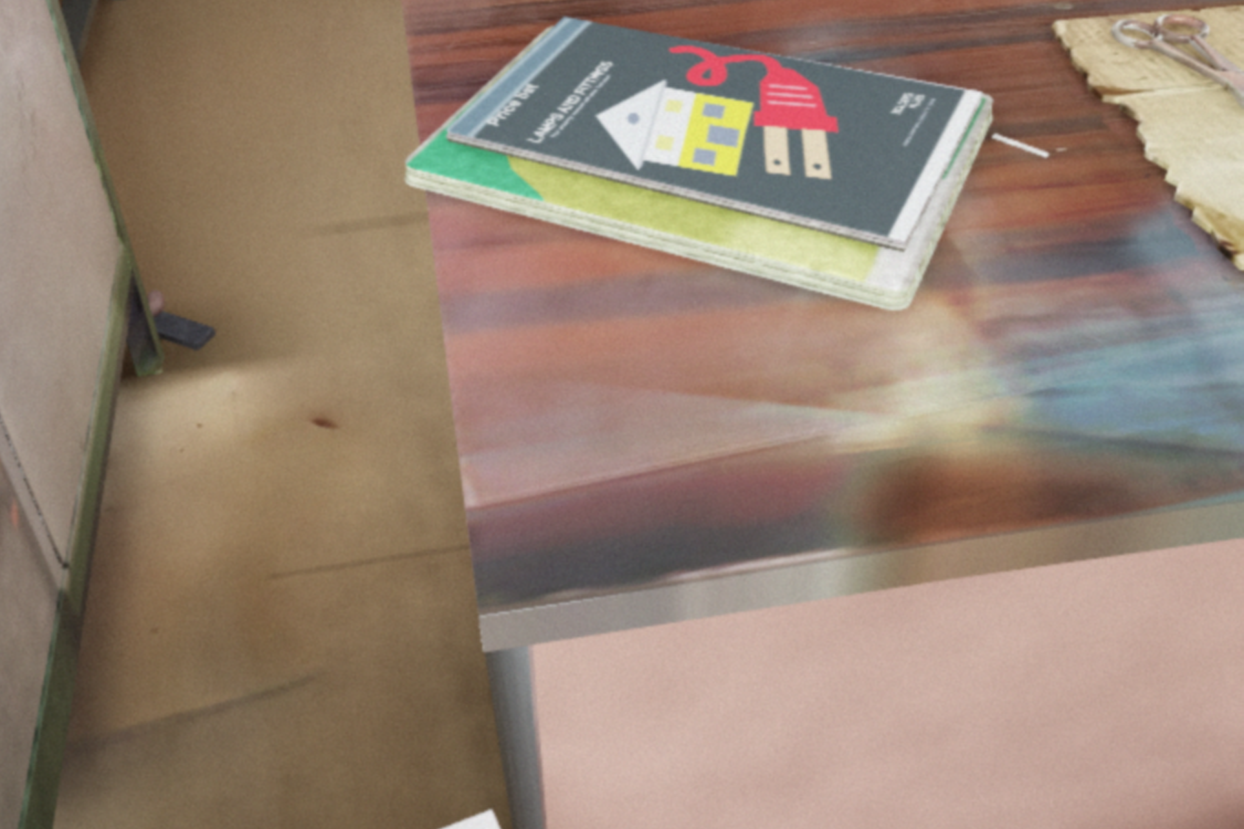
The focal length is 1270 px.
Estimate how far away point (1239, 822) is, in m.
0.57
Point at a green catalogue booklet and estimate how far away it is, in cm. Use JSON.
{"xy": [601, 207], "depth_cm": 55.2}
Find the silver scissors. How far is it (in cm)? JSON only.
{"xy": [1228, 77], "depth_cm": 61.8}
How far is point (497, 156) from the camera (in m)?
0.59
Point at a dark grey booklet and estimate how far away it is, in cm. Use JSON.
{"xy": [749, 156], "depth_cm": 56.7}
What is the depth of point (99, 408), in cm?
136.6
